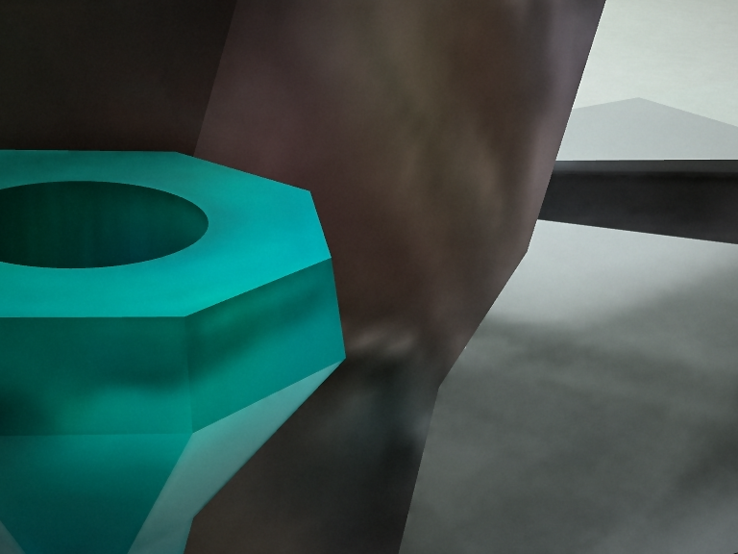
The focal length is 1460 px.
1. Which one is less deep in the scene, the spot at (722, 195) or the spot at (397, 344)?
The spot at (397, 344).
2. Depth to the spot at (556, 280), please.
92.6 cm.
3. Is the spot at (155, 299) less than 40 cm out from the lens?
Yes.
4. Find the depth of the spot at (223, 516).
52.0 cm.
5. Distance of the spot at (311, 166) from camera < 30 cm?
No.
6. Next, the distance between the spot at (556, 280) and the spot at (311, 166).
47.6 cm.
